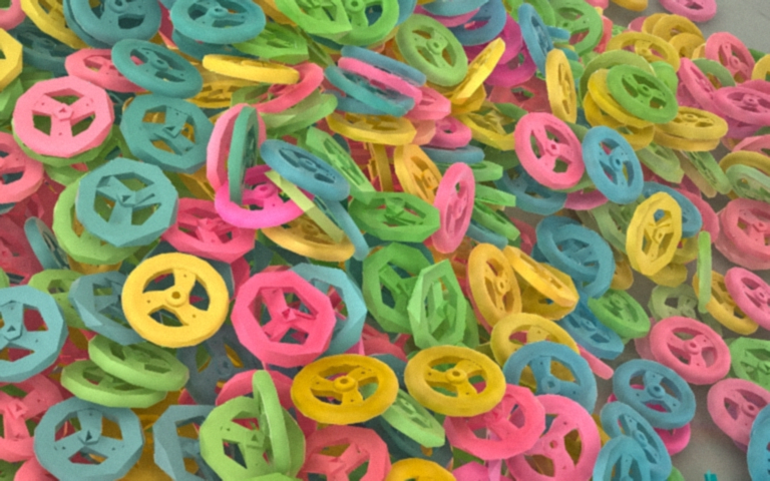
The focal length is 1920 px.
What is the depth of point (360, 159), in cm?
64.8
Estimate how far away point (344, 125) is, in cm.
62.2
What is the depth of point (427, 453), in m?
0.585
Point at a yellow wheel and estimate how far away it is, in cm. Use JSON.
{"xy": [466, 405], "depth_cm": 56.2}
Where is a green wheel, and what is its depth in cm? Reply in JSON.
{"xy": [266, 398], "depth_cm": 52.4}
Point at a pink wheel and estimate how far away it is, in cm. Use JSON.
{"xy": [716, 409], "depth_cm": 66.3}
